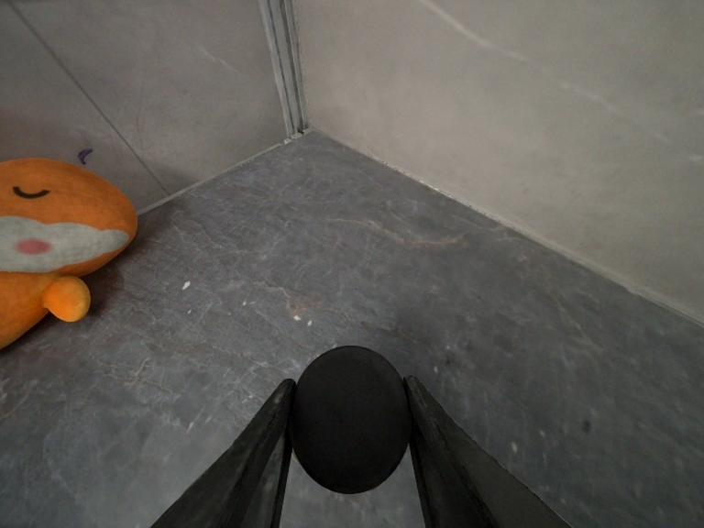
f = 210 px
Measured from the camera, the point at x=23, y=209 is 18cm away.
From the viewpoint of this photo, the spice jar at pixel x=345, y=410 is 8cm away.
The estimated depth of the point at x=234, y=522 from the camera is 4cm.
The point at x=148, y=423 has a depth from the camera of 17cm.
The spice jar at pixel x=345, y=410 lies at a distance from the point at x=680, y=63 of about 33cm.
